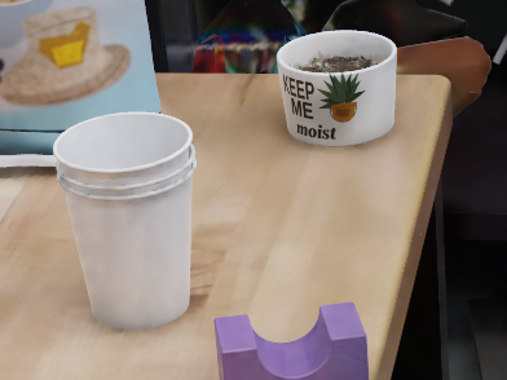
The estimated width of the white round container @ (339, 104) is 7.7 centimeters.
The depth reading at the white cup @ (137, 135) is 110.1 centimeters.
